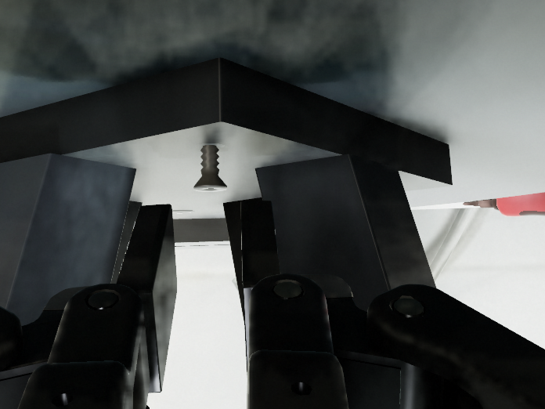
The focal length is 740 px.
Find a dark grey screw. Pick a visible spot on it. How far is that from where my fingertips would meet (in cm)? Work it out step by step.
Where the fingertips would meet: at (208, 244), depth ≈ 16.5 cm
Dark grey screw: at (210, 172), depth ≈ 17.2 cm
Ahead = object depth - fingertip depth = 17.2 - 16.5 = 0.7 cm
Right of the fingertips ≈ 0.0 cm
Down from the fingertips ≈ -1.5 cm
Total distance = sqrt(ahead^2 + right^2 + down^2) = sqrt(0.7^2 + 0.0^2 + (-1.5)^2) = 1.7 cm
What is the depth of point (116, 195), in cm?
19.5
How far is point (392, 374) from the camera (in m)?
0.110
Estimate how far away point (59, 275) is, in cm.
17.6
